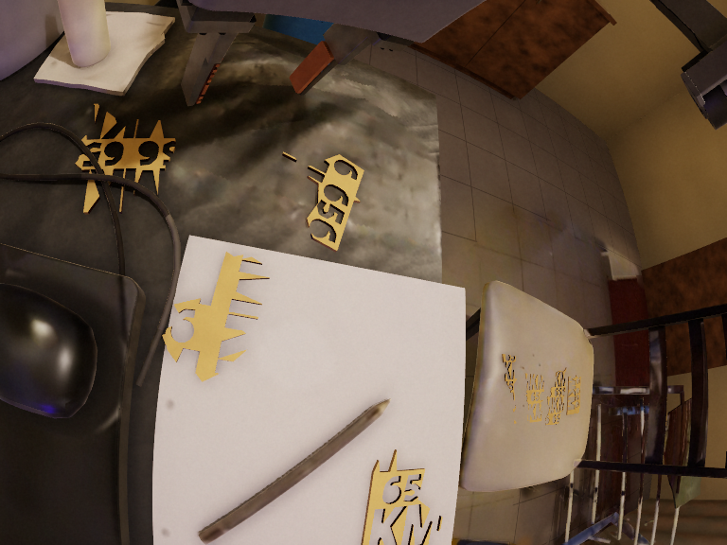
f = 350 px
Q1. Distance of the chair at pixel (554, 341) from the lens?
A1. approx. 71.8 centimeters

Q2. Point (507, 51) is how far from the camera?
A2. approx. 151.3 centimeters

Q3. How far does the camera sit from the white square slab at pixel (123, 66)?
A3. approx. 19.5 centimeters

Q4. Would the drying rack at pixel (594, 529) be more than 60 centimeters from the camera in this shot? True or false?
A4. true

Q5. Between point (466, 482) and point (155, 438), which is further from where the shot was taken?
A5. point (466, 482)

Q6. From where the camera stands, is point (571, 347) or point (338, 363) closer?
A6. point (338, 363)

